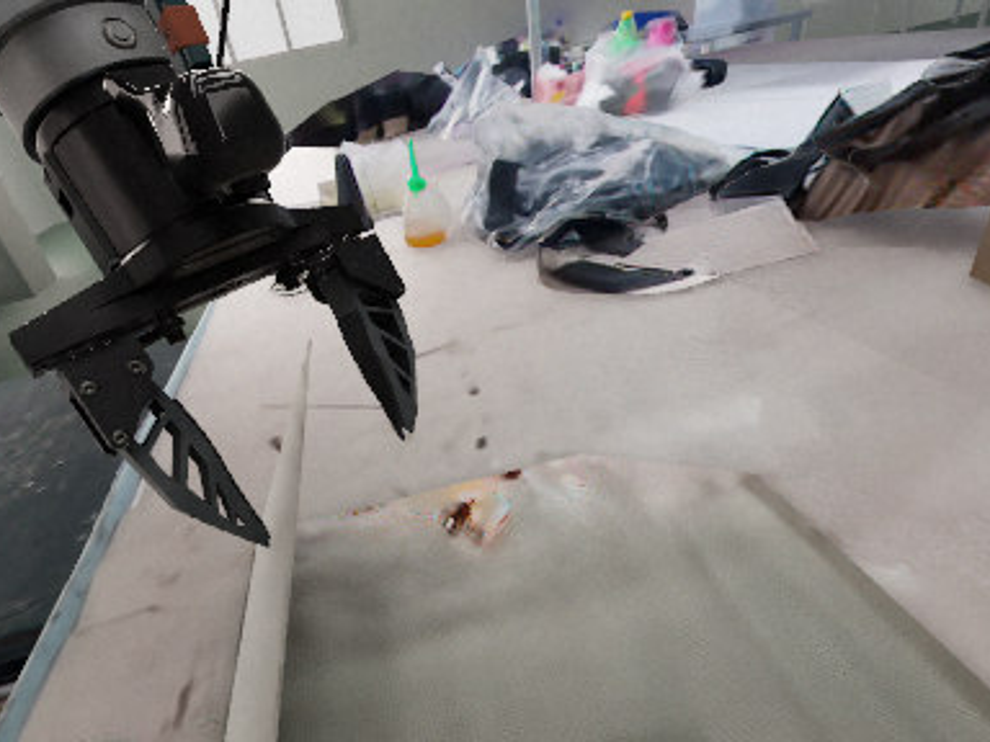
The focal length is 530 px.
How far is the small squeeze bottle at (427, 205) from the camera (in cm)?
75.5
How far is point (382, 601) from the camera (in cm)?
28.7
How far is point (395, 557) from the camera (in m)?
0.310
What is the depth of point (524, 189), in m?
0.799
